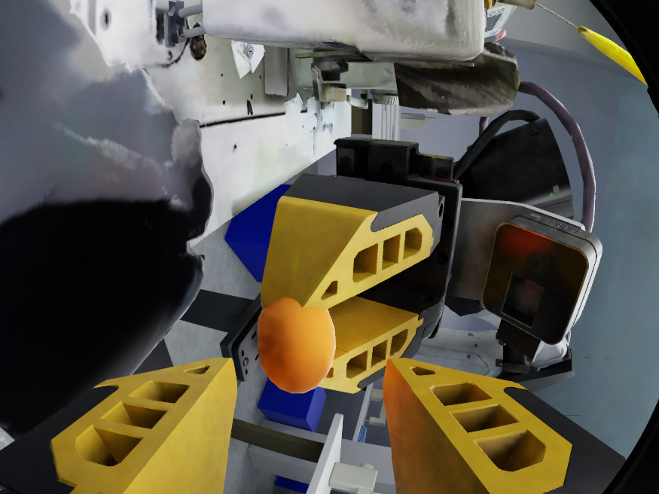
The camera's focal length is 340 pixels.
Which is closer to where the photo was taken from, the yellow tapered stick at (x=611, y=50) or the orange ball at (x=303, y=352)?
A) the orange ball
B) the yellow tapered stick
A)
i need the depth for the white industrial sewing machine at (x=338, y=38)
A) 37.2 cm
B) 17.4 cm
B)
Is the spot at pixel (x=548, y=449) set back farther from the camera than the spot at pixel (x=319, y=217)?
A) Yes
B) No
B)
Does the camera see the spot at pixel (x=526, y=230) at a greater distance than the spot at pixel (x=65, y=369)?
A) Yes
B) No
B)
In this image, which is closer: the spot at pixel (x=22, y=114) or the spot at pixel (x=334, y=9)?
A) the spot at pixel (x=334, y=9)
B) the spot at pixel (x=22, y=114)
B)
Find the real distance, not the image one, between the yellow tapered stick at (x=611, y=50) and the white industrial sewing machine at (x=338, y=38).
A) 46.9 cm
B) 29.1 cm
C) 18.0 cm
C)
